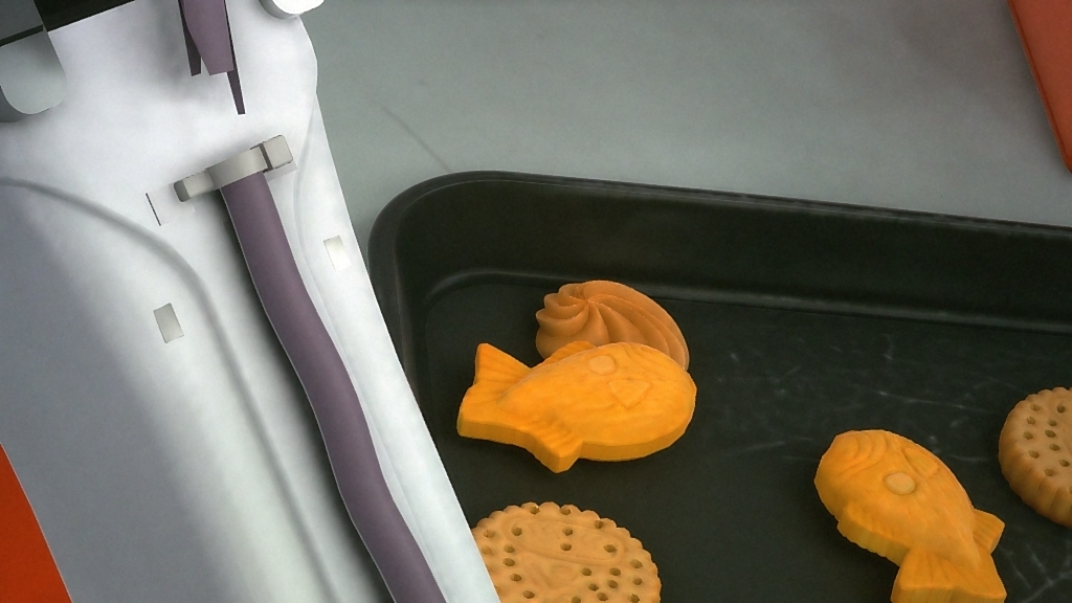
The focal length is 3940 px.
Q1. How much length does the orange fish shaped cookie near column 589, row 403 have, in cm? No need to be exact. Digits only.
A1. 6

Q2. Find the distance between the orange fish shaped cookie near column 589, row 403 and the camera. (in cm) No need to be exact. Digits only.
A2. 97

